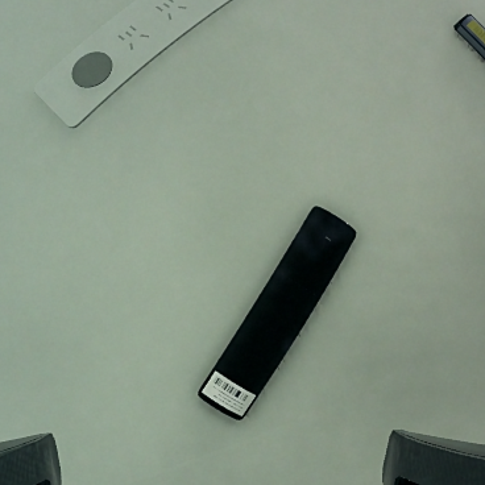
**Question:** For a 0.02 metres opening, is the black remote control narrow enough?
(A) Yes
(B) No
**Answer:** (B) No

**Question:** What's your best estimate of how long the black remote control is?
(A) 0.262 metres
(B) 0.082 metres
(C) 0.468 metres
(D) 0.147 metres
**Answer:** (D) 0.147 metres

